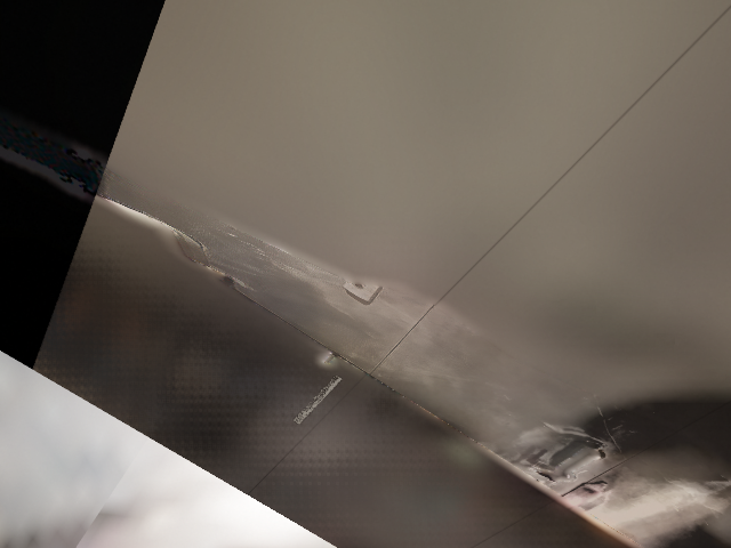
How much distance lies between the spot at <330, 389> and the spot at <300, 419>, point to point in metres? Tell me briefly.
roughly 0.21 m
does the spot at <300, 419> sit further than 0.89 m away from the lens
yes
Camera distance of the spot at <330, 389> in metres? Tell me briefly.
About 2.06 m from the camera.
